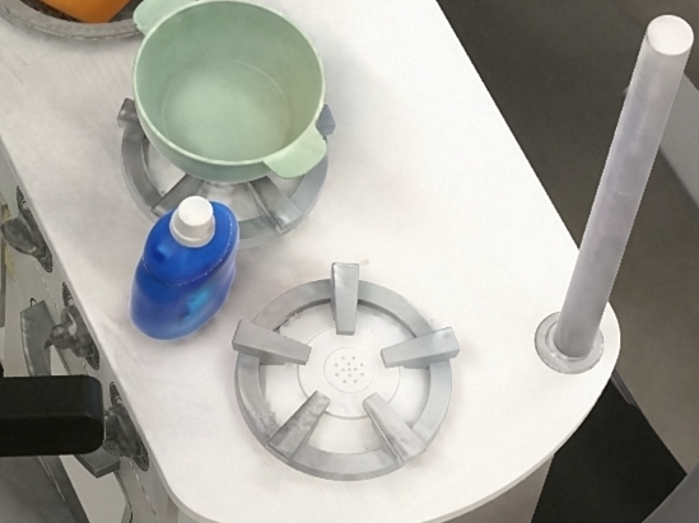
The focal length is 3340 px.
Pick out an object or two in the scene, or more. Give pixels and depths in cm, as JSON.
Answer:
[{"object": "blue detergent bottle", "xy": [186, 274], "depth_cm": 196.5}, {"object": "light green container", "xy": [231, 124], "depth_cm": 208.2}]

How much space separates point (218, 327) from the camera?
2.051 meters

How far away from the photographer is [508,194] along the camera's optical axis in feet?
6.941

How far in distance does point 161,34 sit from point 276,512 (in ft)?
1.008

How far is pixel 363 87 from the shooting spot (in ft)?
7.031

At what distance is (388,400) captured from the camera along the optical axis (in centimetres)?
202.2

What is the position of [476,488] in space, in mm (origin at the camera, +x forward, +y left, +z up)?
(2017, -77, -136)

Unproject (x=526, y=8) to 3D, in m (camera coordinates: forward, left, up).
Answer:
(3.236, -0.172, 0.246)

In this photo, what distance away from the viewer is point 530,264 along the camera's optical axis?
2.093 m

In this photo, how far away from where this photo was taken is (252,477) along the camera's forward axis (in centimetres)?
200.6

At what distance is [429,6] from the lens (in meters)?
2.177

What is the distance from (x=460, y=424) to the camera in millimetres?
2036

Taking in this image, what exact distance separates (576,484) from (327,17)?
522 mm

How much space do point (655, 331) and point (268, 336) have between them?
1.114m
